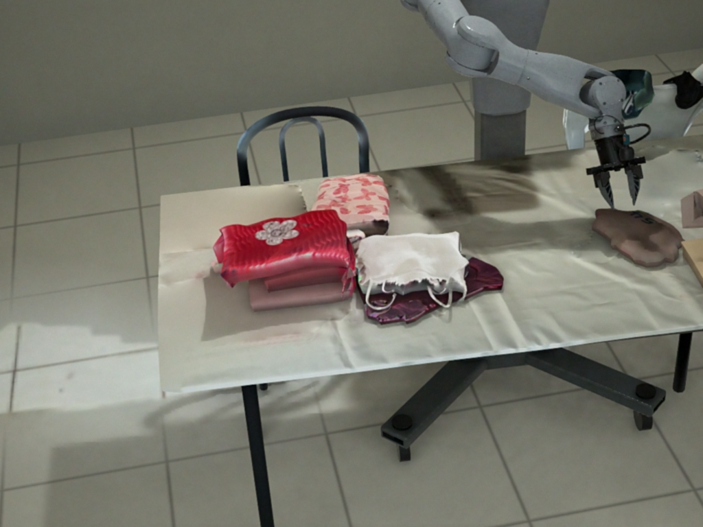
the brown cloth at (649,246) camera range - 2.77 m
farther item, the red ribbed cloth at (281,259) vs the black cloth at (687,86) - The black cloth
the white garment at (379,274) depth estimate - 2.70 m
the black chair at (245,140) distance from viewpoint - 3.08 m
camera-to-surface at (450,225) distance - 2.94 m
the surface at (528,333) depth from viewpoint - 2.59 m
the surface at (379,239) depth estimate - 2.80 m
